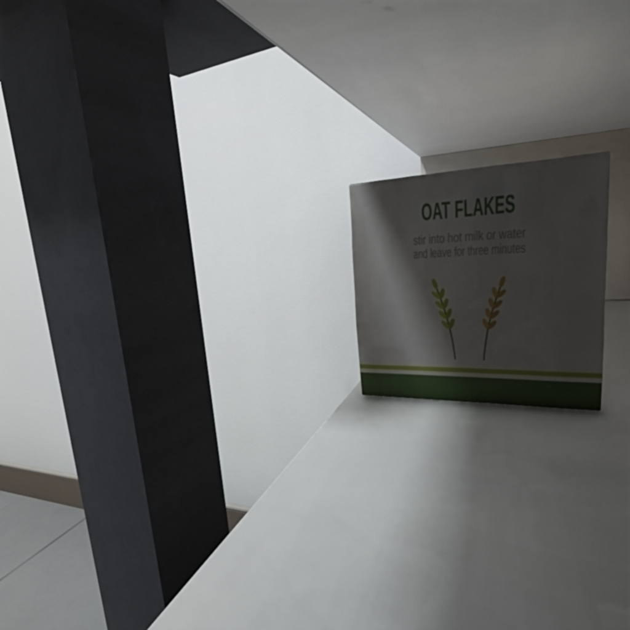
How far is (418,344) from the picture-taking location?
0.888ft

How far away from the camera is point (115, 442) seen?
207mm

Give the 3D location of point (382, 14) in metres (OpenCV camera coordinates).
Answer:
(0.028, -0.125, 0.184)

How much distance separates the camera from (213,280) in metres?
0.793

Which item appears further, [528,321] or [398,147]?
[398,147]

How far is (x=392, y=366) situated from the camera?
0.279 m

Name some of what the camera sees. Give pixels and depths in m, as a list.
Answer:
- white box (509, 309): 0.247 m

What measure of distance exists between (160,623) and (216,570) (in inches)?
0.90

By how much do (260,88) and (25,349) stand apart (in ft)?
2.623

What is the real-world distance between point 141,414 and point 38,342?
0.971 metres

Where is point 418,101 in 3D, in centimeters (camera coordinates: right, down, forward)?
(7.4, -15.3, 31.8)

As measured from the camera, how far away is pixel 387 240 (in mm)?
265

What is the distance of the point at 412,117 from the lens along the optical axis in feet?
1.199

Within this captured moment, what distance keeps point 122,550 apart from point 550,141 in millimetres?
578

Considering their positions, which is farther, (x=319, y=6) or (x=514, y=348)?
(x=514, y=348)

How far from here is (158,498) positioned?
21.1 centimetres

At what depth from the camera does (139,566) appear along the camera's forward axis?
0.717 ft

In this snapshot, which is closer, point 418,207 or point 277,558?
point 277,558
